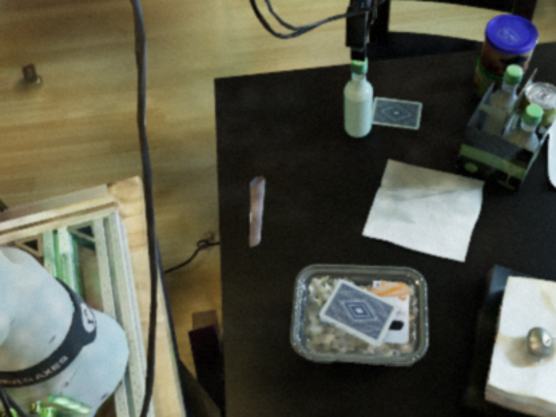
Of the two, the clear plastic container at column 425, row 342 and the white paper napkin at column 419, row 202, which is closest to the camera? Tell me briefly.
The clear plastic container is in front.
How much distance separates the camera from the surface at column 544, row 68? A rough figure will do. Tell me briefly.
111cm or so.
Depth to the surface at column 340, row 108, please. A rough figure will do. Tell me briefly.
110cm.
Which has the lower depth value, the surface at column 277, row 111 or the surface at column 412, row 374? Tell me briefly.
The surface at column 412, row 374.
